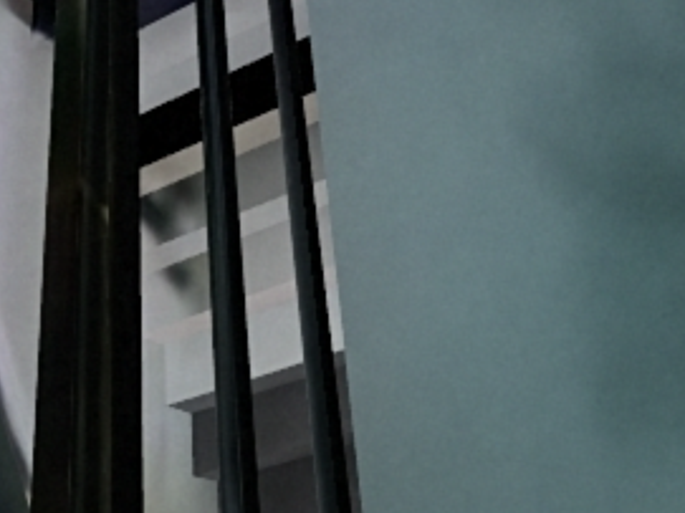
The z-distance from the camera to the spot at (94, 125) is 0.827 meters.
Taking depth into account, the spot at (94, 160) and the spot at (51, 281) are 0.128 meters apart.
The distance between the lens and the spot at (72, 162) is 0.793 meters.
